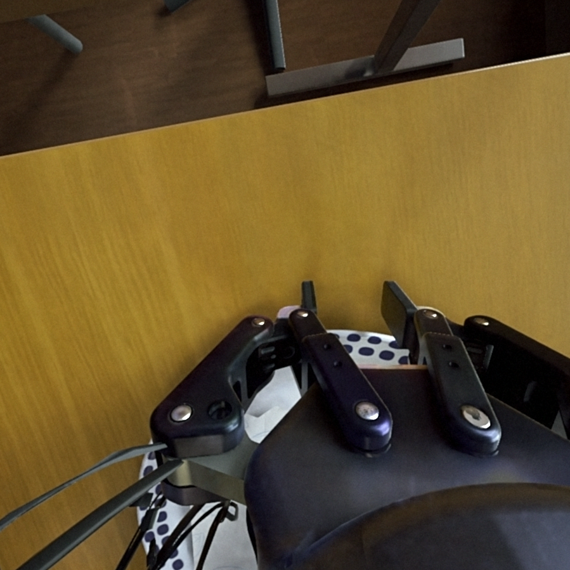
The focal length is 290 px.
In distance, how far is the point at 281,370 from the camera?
188 millimetres

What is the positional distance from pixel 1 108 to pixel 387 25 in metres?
1.172

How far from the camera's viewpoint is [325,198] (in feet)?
0.544

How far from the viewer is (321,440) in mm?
75

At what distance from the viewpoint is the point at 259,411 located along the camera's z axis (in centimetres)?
20.4

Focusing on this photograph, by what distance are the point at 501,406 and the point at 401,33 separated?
0.768 m

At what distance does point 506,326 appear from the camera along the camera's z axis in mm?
112

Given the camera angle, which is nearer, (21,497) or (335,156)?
(335,156)

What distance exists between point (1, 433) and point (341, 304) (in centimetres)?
25.3

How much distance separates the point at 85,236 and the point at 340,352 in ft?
0.566

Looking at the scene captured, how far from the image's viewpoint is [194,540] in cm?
22.3

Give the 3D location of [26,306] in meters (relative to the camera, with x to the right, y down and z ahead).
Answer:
(-0.165, 0.011, 0.194)

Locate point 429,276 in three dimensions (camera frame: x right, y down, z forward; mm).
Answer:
(92, -8, 176)

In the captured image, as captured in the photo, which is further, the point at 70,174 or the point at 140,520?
the point at 140,520

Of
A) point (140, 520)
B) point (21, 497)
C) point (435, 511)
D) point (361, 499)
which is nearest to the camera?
point (435, 511)

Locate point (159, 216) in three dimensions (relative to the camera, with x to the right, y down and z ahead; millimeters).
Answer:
(-75, -44, 174)

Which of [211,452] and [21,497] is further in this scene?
[21,497]

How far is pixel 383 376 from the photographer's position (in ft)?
0.306

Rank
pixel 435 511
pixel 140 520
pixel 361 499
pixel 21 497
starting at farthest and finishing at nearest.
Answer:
pixel 21 497, pixel 140 520, pixel 361 499, pixel 435 511

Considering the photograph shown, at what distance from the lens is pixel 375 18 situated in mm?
716

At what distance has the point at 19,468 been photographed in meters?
0.229

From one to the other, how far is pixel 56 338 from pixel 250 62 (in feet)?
2.938

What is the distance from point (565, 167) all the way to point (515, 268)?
0.213 ft
